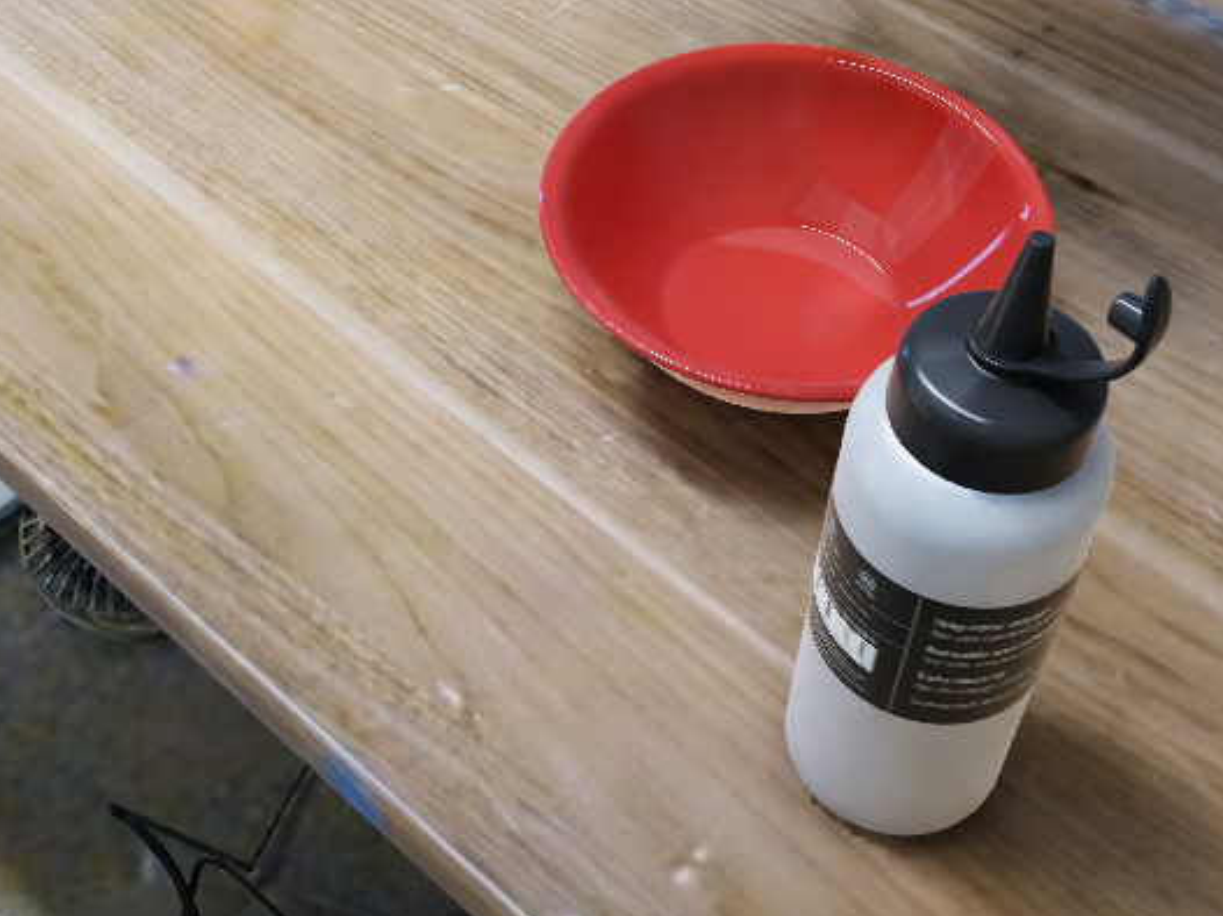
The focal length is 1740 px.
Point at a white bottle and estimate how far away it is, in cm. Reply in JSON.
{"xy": [945, 621], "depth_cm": 39.3}
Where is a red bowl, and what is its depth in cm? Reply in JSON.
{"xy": [763, 254], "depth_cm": 61.5}
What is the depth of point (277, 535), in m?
0.534
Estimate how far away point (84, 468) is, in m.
0.549
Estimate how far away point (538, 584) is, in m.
0.526
